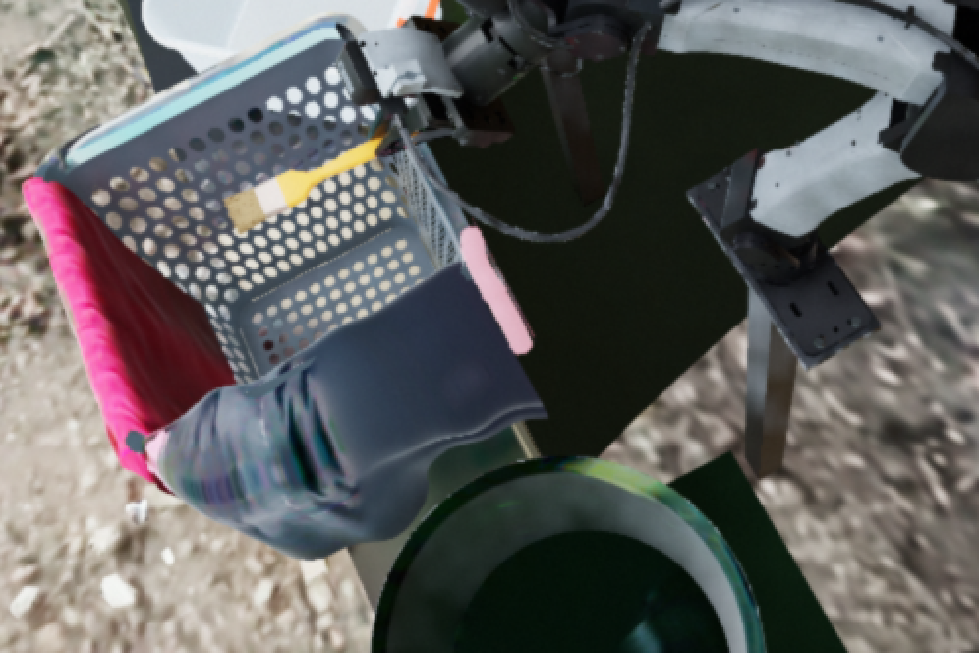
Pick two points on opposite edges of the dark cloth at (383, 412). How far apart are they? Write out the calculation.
Actual size ≈ 30.5 cm
Edge pixels: (215, 521), (526, 321)
Size in pixels = √((526 − 215)² + (521 − 321)²) = 370 px
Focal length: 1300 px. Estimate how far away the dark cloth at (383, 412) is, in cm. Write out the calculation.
Depth = focal length × actual size / size in pixels = 1300 × 30.5 / 370 = 107.2 cm
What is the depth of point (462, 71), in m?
0.934
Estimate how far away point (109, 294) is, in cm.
117.6
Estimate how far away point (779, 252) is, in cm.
112.2
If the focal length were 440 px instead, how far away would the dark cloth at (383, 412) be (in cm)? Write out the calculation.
Depth = focal length × actual size / size in pixels = 440 × 30.5 / 370 = 36.3 cm
